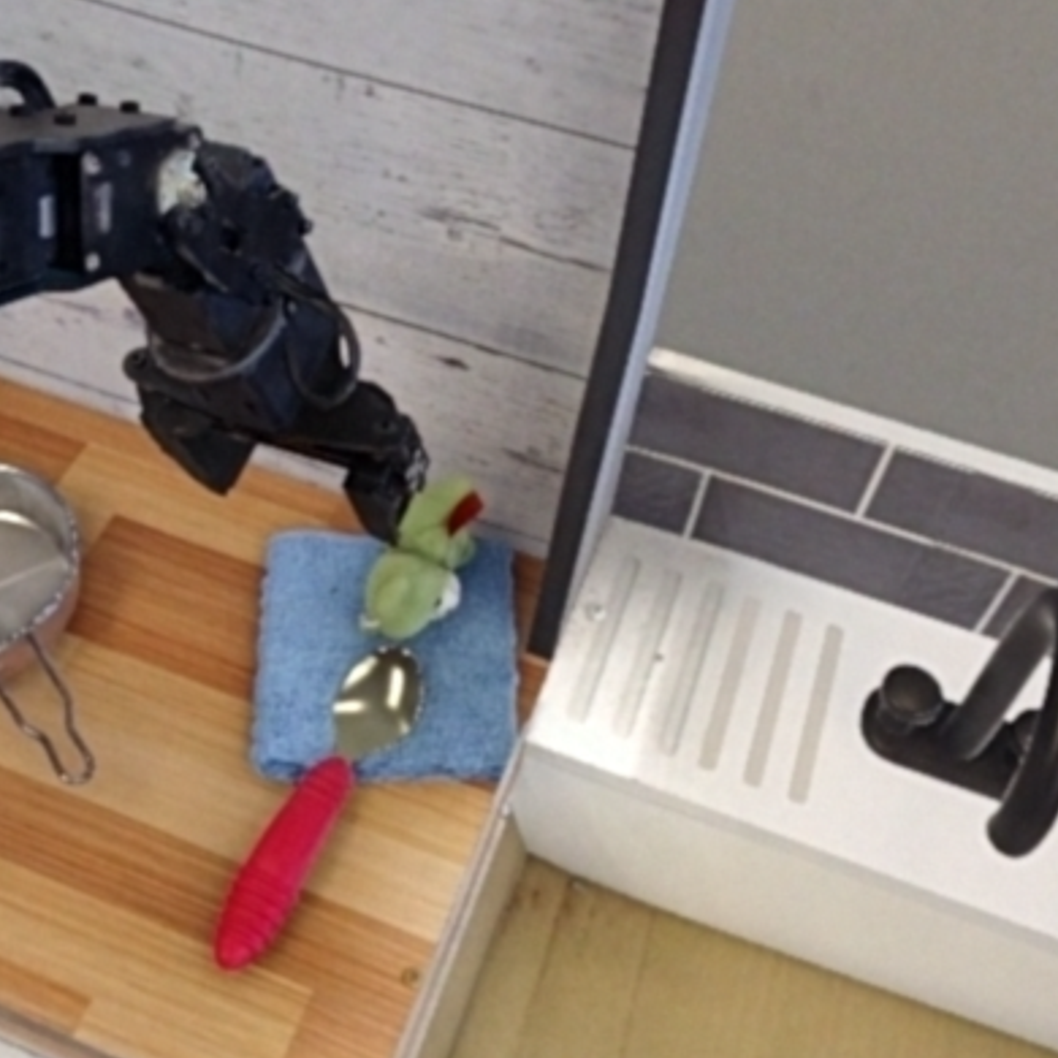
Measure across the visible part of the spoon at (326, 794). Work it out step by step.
True size ≈ 13.2 cm
Edges: (227, 971), (408, 651)
Size in pixels = sqrt((408 - 227)^2 + (971 - 651)^2) = 368 px
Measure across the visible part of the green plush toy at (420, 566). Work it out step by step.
True size ≈ 6.6 cm
Edges: (396, 639), (450, 477)
Size in pixels = sqrt((450 - 396)^2 + (639 - 477)^2) = 171 px
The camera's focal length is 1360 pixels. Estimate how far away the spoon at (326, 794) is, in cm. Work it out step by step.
Distance from the camera = focal length * true size / size in pixels = 1360 * 13.2 / 368 = 48.8 cm
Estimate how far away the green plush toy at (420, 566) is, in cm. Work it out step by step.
Distance from the camera = focal length * true size / size in pixels = 1360 * 6.6 / 171 = 52.5 cm
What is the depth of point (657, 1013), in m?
0.570
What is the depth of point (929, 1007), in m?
0.572
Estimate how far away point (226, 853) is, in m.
0.497
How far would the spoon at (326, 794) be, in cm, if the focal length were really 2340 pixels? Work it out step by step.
Distance from the camera = focal length * true size / size in pixels = 2340 * 13.2 / 368 = 83.9 cm
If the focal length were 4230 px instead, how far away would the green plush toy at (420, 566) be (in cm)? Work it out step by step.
Distance from the camera = focal length * true size / size in pixels = 4230 * 6.6 / 171 = 163.3 cm
